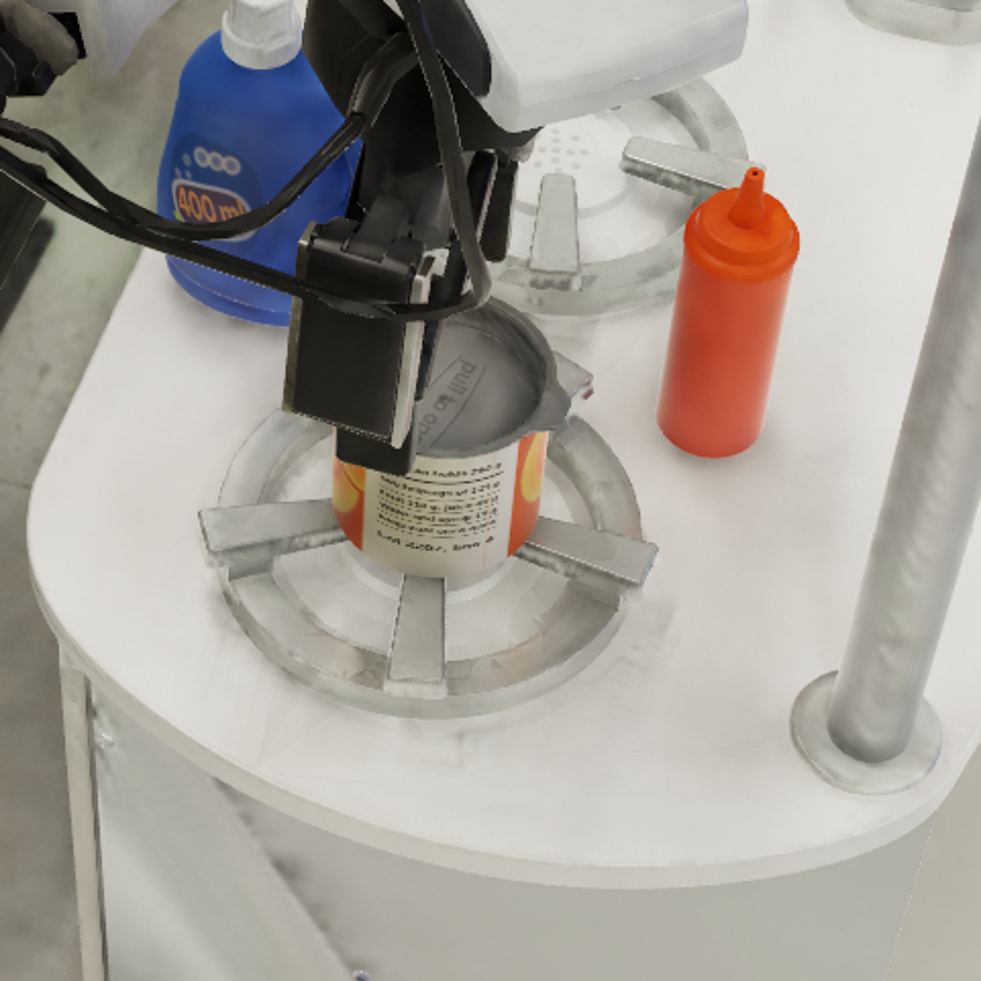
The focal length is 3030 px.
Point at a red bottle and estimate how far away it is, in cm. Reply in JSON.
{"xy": [733, 402], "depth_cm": 94.3}
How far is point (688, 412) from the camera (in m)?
0.95
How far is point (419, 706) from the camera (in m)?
0.89
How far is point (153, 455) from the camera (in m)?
0.96
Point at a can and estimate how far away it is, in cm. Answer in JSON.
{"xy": [421, 519], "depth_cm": 87.7}
